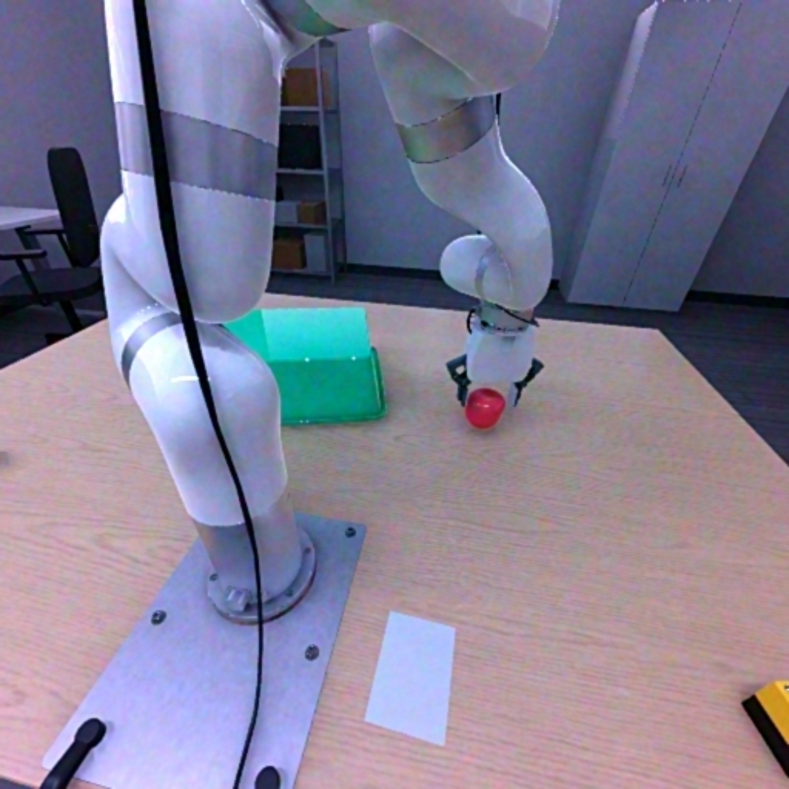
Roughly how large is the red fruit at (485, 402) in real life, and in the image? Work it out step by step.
True span ≈ 7.8 cm
Edge pixels: (477, 428), (490, 388)
Apparent span = √((490 - 477)² + (428 - 388)²) = 42 px
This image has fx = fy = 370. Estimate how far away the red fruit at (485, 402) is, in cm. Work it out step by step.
Distance from the camera = focal length · true span / apparent span = 370 · 7.8 / 42 = 68.7 cm
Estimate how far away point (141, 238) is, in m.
0.222
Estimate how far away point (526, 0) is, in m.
0.222
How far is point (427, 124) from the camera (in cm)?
31.6
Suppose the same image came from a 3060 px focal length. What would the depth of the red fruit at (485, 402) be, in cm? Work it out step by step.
Distance from the camera = focal length · true span / apparent span = 3060 · 7.8 / 42 = 568.3 cm
